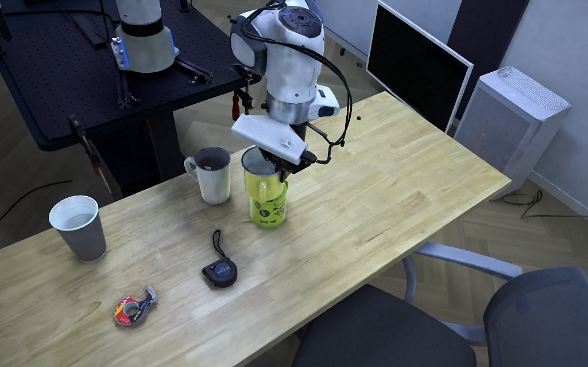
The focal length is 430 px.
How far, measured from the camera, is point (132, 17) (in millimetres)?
1153

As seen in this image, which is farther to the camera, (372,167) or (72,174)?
(72,174)

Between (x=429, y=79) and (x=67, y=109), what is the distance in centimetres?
169.0

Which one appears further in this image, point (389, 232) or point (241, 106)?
point (241, 106)

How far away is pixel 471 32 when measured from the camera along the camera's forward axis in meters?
2.19

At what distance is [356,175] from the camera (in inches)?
47.13

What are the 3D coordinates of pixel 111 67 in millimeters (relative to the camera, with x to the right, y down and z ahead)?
(-562, -356, 1336)

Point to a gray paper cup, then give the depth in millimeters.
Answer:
(74, 213), 928 millimeters

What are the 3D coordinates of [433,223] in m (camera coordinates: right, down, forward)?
(0.351, 0.101, 1.096)

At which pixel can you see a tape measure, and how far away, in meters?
(221,268), 0.925 meters

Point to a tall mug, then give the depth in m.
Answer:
[218,178], 1.017 m

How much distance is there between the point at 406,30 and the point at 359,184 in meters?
1.38

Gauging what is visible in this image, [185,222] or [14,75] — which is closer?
[185,222]

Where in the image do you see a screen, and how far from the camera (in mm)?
[396, 63], 2393 mm

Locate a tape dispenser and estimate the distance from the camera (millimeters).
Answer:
[138, 316], 855 millimeters

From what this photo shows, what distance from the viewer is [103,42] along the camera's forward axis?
139.9cm

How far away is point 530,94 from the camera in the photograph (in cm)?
185.7

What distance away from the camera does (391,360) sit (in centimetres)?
106.9

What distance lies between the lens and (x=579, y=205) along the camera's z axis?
2068 millimetres

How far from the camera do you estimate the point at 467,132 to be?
2081 mm

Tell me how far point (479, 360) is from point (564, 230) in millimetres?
852

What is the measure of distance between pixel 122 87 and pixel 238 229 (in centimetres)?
55.6
